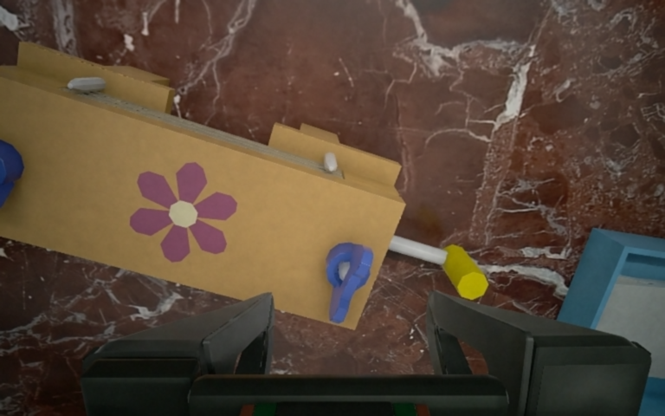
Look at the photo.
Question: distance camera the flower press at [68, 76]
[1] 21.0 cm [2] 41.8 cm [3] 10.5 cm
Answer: 1

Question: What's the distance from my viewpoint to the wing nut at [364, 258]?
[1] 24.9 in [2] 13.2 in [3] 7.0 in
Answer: 3

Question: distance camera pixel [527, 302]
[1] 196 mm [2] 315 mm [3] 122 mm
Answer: 2

